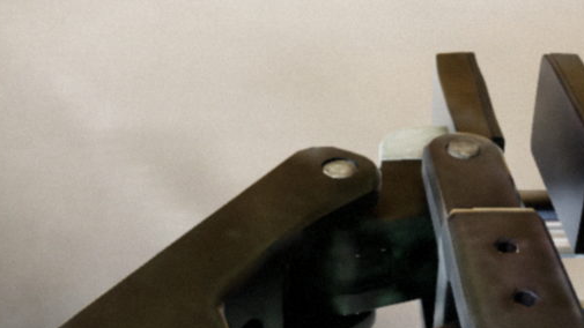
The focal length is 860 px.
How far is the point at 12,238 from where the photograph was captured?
211 mm

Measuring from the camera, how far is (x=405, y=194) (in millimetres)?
124

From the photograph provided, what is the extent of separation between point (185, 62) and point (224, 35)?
0.051 feet

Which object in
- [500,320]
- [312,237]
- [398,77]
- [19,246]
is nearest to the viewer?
[500,320]

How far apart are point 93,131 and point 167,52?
3.4cm

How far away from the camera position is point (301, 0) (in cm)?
26.2

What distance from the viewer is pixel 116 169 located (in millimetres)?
223

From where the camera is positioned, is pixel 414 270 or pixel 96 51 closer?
pixel 414 270

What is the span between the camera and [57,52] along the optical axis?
25.2 centimetres

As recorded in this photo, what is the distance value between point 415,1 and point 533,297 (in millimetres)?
185

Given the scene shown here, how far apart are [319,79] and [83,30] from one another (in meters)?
0.07

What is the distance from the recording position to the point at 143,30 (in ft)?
0.84

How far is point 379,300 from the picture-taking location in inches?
4.88

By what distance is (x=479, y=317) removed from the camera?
84 millimetres

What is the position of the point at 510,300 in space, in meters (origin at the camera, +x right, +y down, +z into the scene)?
(0.022, 0.014, 0.086)

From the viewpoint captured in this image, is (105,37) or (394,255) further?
(105,37)

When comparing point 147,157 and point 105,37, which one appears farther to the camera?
point 105,37

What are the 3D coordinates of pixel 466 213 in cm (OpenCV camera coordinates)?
(2.1, 0.6, 10.0)

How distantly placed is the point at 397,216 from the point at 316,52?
0.442 ft

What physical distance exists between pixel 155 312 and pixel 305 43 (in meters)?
0.17

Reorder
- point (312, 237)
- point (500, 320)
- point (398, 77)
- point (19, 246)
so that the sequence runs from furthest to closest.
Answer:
point (398, 77) > point (19, 246) > point (312, 237) > point (500, 320)

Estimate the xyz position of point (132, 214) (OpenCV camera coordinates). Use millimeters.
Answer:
(-39, 12, 214)

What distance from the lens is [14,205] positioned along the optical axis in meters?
0.22
